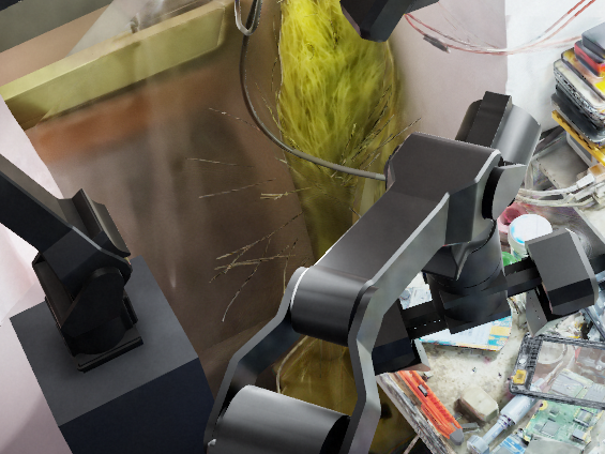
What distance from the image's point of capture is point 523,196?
4.258 feet

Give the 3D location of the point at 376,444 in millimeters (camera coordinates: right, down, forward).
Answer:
(90, 265, 1730)

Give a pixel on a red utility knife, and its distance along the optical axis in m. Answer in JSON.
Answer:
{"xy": [448, 429], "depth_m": 1.189}

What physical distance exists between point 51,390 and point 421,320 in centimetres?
38.3

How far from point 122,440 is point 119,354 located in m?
0.08

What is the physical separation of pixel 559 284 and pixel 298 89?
0.49 meters

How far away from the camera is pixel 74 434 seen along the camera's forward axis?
4.206 feet

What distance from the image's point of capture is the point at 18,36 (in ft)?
5.05

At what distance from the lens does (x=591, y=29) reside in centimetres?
122.5

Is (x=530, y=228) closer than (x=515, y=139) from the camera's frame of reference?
No

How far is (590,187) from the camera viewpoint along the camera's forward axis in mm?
1258

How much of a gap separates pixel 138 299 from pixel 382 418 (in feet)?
1.65

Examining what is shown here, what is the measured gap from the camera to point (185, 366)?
1290 mm

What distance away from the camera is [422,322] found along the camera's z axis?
43.17 inches

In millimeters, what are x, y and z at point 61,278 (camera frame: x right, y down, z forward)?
(-203, 44, 1193)

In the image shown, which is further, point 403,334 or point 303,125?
point 303,125

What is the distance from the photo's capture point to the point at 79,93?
1517 millimetres
